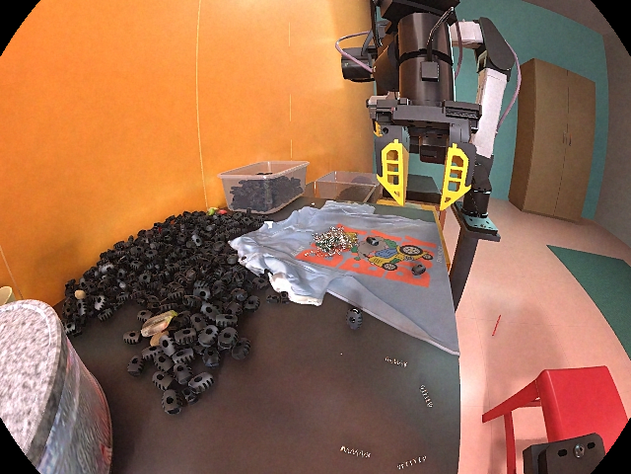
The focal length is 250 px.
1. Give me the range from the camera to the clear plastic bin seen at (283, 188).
548 millimeters.
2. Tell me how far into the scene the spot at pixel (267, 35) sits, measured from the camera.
595 millimeters.
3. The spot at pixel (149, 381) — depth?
156 millimeters.
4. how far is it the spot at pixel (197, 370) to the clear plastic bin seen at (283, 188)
434 millimeters.
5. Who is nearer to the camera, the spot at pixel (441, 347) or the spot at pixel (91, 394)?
The spot at pixel (91, 394).
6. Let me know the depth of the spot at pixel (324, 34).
995 millimeters.
